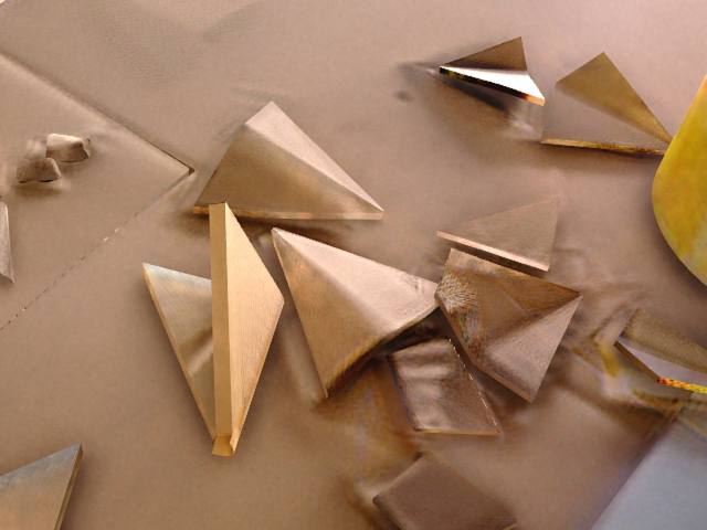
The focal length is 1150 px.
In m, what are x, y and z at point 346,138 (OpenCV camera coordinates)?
(-0.002, -0.042, 0.385)

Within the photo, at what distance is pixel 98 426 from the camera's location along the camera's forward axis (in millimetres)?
306

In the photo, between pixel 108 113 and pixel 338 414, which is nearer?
pixel 338 414

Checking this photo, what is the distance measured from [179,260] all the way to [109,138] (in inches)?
2.11

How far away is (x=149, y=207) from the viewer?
0.355 metres

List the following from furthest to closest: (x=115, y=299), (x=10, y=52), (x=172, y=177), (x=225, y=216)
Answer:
(x=10, y=52) > (x=172, y=177) > (x=115, y=299) > (x=225, y=216)

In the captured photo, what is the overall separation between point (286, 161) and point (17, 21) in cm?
11.5

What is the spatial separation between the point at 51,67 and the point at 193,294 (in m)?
0.111

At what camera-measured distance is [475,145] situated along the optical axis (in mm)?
391

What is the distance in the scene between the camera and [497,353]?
331 millimetres

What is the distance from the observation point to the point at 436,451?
1.028ft

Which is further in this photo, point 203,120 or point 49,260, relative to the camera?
point 203,120

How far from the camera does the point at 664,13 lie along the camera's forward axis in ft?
1.498

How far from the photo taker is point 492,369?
32.6 centimetres

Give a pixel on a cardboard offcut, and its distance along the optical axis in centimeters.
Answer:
(268, 141), 36.8 centimeters

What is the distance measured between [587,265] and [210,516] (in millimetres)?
145

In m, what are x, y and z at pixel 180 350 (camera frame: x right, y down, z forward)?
(-0.048, 0.024, 0.316)

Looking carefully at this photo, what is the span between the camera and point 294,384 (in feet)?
1.054
